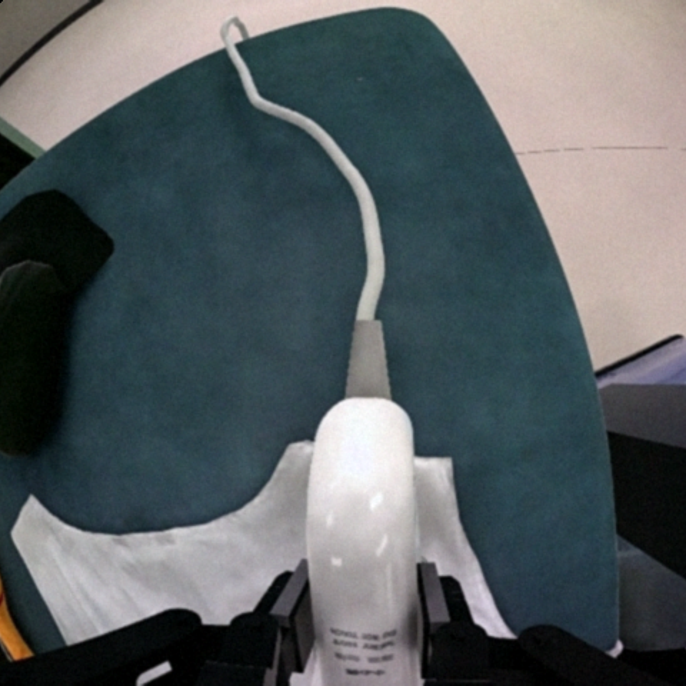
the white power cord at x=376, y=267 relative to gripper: 0.2 centimetres to the right, 11.1 centimetres up, 1.5 centimetres forward
